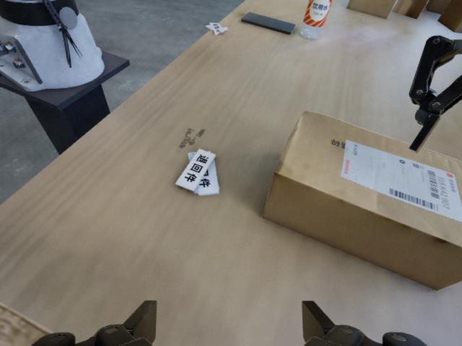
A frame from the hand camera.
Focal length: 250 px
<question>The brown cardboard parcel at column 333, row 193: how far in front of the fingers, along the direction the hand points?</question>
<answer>10 cm</answer>
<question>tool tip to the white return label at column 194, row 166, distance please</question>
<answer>26 cm</answer>
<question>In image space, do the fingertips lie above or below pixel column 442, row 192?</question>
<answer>below</answer>
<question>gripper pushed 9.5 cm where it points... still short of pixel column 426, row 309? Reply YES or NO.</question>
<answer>YES</answer>
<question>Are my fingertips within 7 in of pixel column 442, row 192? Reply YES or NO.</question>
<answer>NO</answer>
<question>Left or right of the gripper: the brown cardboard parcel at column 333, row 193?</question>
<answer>right</answer>
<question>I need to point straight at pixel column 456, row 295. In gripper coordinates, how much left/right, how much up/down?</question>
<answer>right: 29 cm, down: 5 cm</answer>
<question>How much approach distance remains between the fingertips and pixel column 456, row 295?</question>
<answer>17 cm</answer>
